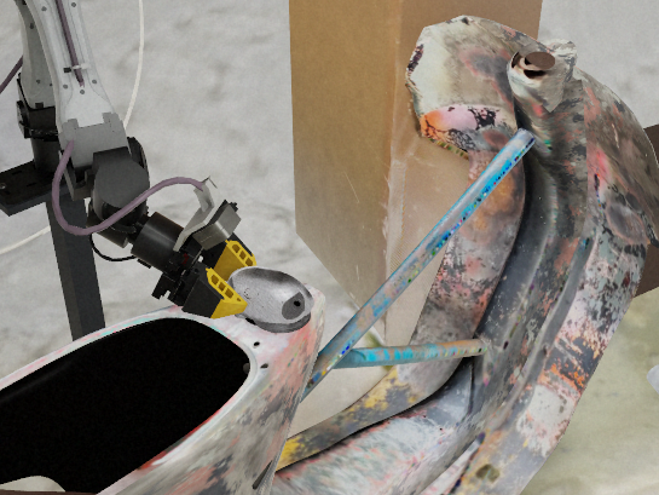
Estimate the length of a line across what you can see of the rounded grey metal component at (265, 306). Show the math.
Actual span ≈ 7.1 cm
Opposite edges: (259, 327), (278, 271)
Span in the image = √((278 - 259)² + (327 - 271)²) = 59 px
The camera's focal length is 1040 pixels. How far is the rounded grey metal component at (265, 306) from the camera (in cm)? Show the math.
Depth = focal length · actual span / span in the image = 1040 · 7.1 / 59 = 125.2 cm
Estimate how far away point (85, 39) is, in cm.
116.3
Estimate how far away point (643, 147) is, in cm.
137.4
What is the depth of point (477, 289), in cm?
180.6
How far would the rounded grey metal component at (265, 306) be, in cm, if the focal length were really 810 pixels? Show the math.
Depth = focal length · actual span / span in the image = 810 · 7.1 / 59 = 97.5 cm
